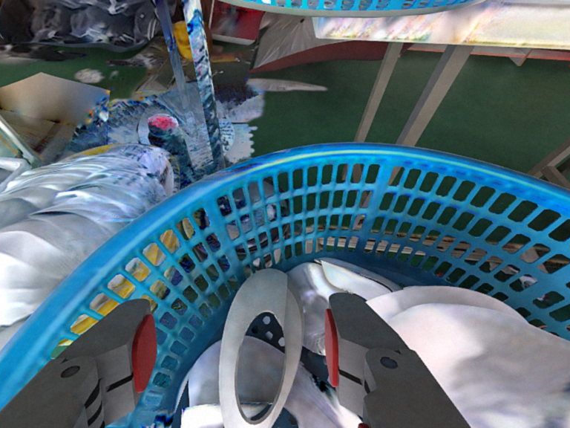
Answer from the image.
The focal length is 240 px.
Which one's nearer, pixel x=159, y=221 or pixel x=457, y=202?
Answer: pixel x=159, y=221
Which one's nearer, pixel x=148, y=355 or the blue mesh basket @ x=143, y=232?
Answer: pixel x=148, y=355
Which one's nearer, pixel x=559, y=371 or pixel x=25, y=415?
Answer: pixel x=25, y=415
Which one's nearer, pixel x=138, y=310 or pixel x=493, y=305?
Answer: pixel x=138, y=310
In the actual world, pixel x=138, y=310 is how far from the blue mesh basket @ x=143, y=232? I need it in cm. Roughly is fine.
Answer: about 8 cm
